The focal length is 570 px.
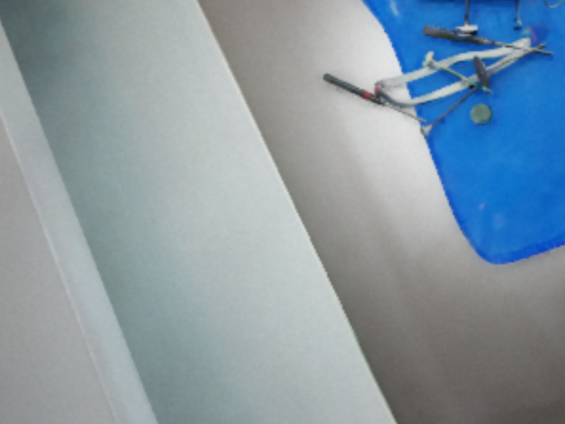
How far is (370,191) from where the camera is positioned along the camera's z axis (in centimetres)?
37.1

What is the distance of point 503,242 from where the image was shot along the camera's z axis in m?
0.339

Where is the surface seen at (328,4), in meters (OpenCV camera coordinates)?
(0.032, -0.143, 0.381)

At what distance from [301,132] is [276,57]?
0.185 ft

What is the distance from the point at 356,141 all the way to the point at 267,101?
2.79 inches

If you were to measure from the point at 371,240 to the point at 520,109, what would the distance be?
125 millimetres

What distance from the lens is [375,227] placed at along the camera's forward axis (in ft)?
1.212

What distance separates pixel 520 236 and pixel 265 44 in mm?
215

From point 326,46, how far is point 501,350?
0.227 m

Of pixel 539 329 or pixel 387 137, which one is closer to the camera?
pixel 539 329

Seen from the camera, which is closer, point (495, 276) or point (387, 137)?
point (495, 276)

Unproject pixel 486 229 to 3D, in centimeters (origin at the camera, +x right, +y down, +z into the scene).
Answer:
(12.6, 1.1, 34.2)

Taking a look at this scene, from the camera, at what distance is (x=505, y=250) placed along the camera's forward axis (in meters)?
0.339

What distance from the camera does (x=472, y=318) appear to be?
1.143 feet

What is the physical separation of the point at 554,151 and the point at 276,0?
0.213 metres

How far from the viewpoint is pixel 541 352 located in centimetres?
33.5

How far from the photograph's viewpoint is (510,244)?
1.107 feet

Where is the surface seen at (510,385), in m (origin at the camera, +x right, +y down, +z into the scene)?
(0.138, 0.104, 0.341)

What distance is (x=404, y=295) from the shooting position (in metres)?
0.363

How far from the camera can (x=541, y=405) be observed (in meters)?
0.335

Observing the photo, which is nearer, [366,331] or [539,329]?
[539,329]
